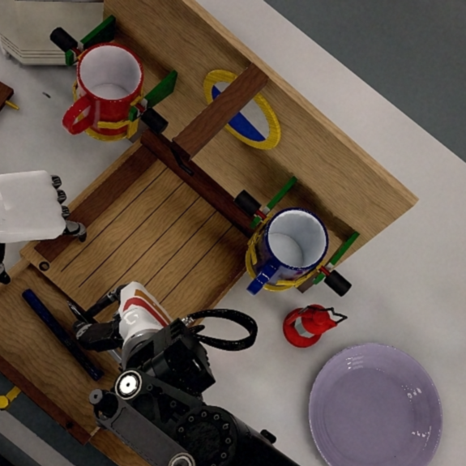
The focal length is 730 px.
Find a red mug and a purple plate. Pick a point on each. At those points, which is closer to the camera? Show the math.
Red mug: at (118, 72), depth ≈ 85.4 cm
Purple plate: at (374, 425), depth ≈ 103.3 cm
Compare the depths: 85.4 < 103.3
Closer: red mug
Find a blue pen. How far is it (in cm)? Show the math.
Pixel: (51, 322)
Edges: (24, 291), (100, 378)
Apparent span = √((100 - 24)² + (378 - 291)²) = 116 px
Physical span ≈ 15.0 cm
Distance = focal length · physical span / apparent span = 730 · 15.0 / 116 = 94.4 cm
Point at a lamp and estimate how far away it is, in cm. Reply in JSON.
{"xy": [301, 321], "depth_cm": 98.0}
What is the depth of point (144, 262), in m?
0.965
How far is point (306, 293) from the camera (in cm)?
106.6
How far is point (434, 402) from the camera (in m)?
1.040
